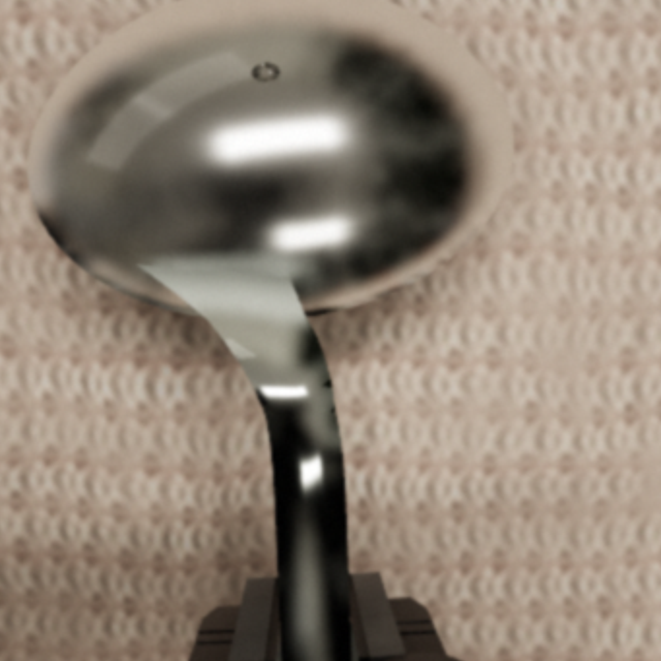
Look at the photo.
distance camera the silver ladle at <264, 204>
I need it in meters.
0.125 m
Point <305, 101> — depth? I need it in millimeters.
125 mm
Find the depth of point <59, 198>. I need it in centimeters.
13.4 cm
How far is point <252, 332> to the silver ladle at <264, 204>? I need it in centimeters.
1.9 cm
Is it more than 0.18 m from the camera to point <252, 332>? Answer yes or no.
no
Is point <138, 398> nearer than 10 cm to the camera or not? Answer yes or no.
no
